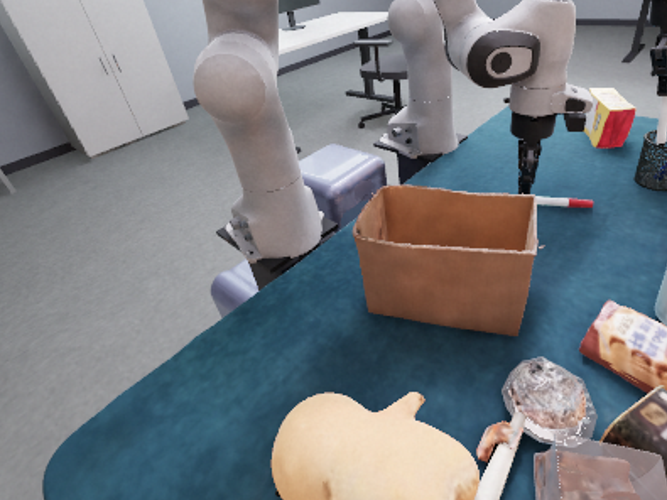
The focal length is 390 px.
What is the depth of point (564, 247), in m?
0.689
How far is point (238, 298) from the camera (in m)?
1.162
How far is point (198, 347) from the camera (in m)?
0.597
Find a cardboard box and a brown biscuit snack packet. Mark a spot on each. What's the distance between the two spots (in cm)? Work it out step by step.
Cardboard box: at (453, 259), depth ≈ 49.8 cm
Brown biscuit snack packet: at (642, 347), depth ≈ 46.8 cm
Offset in the image plane ≈ 24.1 cm
Depth offset = 49.8 − 46.8 = 3.0 cm
Total distance = √(offset in the image plane² + depth offset²) = √(24.1² + 3.0²) = 24.3 cm
